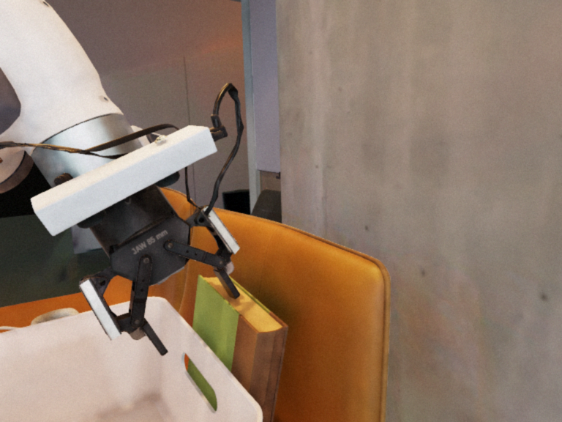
Which has the larger depth value, the point at x=7, y=15 or the point at x=115, y=378? The point at x=115, y=378
Which has the larger depth value, the point at x=178, y=162 or the point at x=232, y=157? The point at x=232, y=157
Which has the larger depth value, the point at x=124, y=319 or the point at x=108, y=374? The point at x=108, y=374
Taking 100mm as the threshold, is the point at x=385, y=304 beyond it from the camera? Reply YES or NO. YES
